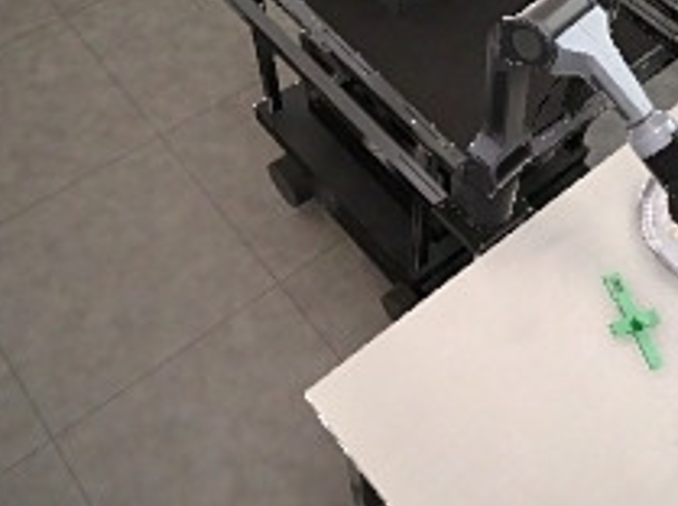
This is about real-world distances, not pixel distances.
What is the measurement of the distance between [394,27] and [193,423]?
39.89 inches

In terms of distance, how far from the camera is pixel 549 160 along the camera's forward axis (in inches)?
71.23

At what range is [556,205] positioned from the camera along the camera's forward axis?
3.852 ft

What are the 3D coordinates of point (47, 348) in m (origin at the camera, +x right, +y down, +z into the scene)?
(-0.674, 0.212, 1.936)

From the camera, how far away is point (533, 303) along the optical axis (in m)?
1.100

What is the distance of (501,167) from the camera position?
1003 millimetres

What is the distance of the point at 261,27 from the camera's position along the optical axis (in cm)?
138.0

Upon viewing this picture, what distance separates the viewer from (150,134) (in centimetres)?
222.1

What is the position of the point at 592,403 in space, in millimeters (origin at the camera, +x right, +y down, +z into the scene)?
(355, 206, 1026)

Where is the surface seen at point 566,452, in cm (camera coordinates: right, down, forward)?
(30.8, 26.2, 100.0)

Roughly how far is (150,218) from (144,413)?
0.520 metres

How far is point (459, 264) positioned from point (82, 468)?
941 millimetres

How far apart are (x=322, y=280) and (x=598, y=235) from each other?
94.4cm

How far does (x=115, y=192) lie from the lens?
2.134 meters

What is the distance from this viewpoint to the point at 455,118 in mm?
1290

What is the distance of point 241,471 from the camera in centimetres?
177.0
